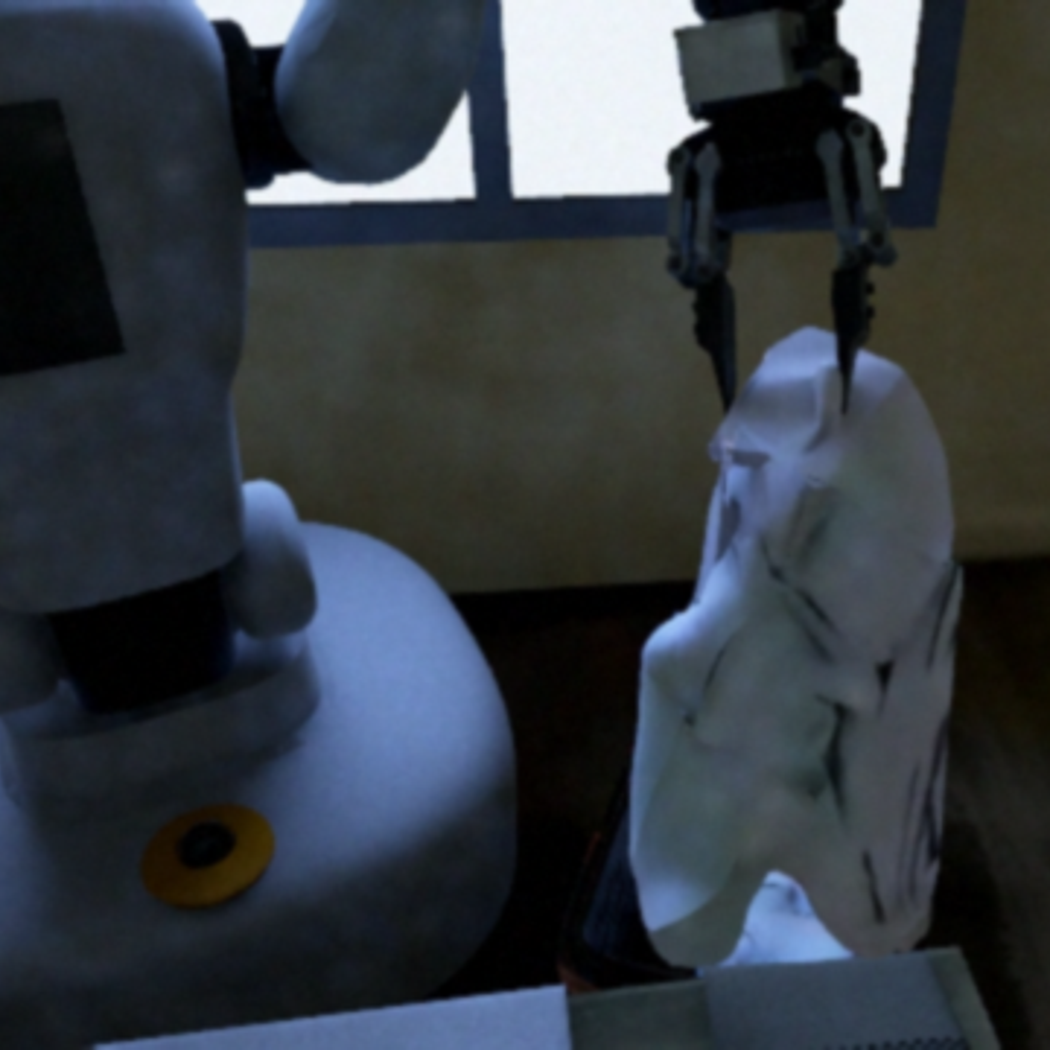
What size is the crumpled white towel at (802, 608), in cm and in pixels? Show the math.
Physical size ≈ 24.2 cm
Edges: (780, 871), (826, 332)
Size in pixels = √((826 − 780)² + (871 − 332)²) = 541 px
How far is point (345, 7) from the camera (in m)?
0.742
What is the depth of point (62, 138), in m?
0.676
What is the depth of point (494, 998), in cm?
71.2
